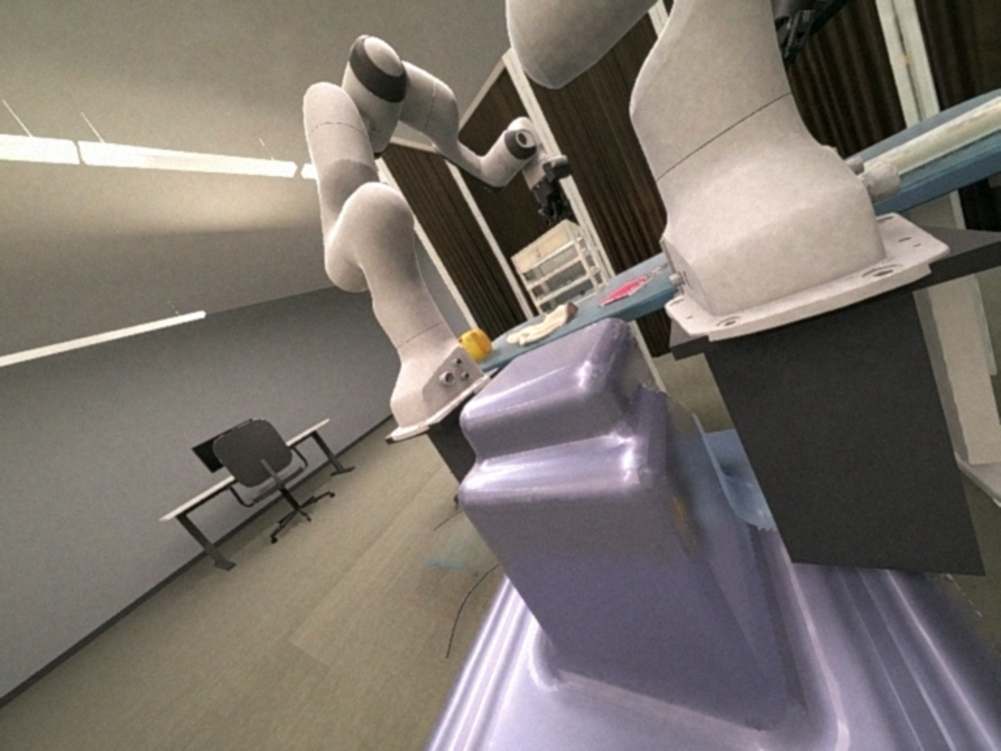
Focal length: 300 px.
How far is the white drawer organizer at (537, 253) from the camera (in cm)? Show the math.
True size ≈ 25.2 cm
Edges: (525, 286), (594, 251)
Size in pixels = √((594 - 525)² + (286 - 251)²) = 77 px
Distance from the camera = focal length · true size / size in pixels = 300 · 25.2 / 77 = 98.2 cm
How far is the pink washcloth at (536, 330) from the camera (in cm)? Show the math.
True size ≈ 20.4 cm
Edges: (512, 344), (577, 307)
Size in pixels = √((577 - 512)² + (344 - 307)²) = 75 px
Distance from the camera = focal length · true size / size in pixels = 300 · 20.4 / 75 = 81.6 cm
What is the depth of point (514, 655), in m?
0.47
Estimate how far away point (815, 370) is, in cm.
27.9
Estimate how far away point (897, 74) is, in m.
0.74
